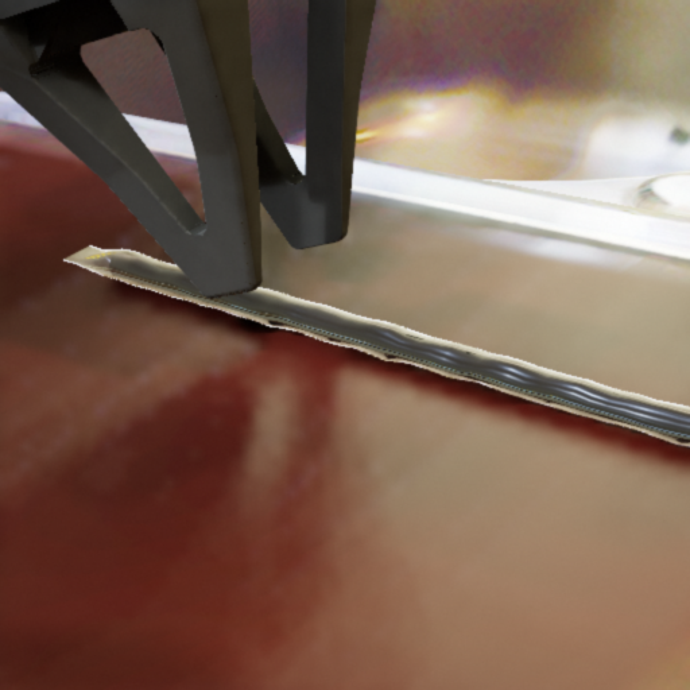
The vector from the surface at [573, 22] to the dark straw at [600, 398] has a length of 68.2 centimetres.
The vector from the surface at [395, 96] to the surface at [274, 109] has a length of 8.5 centimetres.
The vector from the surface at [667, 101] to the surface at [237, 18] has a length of 67.8 centimetres.
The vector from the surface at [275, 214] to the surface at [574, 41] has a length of 63.0 centimetres.
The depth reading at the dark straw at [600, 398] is 42.2 centimetres.
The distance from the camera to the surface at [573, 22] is 107.9 centimetres.
